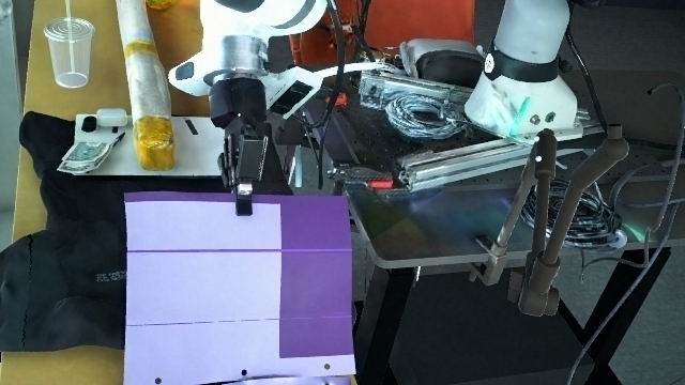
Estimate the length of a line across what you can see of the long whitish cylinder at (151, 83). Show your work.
Actual size ~ 7.2 cm
Edge pixels: (128, 87), (166, 82)
Size in the image = sqrt((166 - 128)**2 + (87 - 82)**2) = 38 px
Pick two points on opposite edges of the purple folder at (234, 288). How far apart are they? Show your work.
Actual size ~ 28.7 cm
Edge pixels: (126, 288), (352, 288)
Size in the image = 352 - 126 = 226 px
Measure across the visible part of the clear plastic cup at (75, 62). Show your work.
Actual size ~ 7.3 cm
Edge pixels: (51, 62), (90, 63)
Size in the image = sqrt((90 - 51)**2 + (63 - 62)**2) = 39 px
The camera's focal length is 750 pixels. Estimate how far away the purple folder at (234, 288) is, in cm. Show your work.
Depth = focal length * actual size / size in the image = 750 * 28.7 / 226 = 95.2 cm
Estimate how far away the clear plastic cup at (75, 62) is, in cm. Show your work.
Depth = focal length * actual size / size in the image = 750 * 7.3 / 39 = 140.4 cm
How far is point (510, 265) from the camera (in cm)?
240.4
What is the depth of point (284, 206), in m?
0.98
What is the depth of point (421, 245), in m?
1.12
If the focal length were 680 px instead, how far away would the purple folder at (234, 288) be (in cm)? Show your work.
Depth = focal length * actual size / size in the image = 680 * 28.7 / 226 = 86.4 cm
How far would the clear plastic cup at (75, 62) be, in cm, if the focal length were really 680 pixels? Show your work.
Depth = focal length * actual size / size in the image = 680 * 7.3 / 39 = 127.3 cm
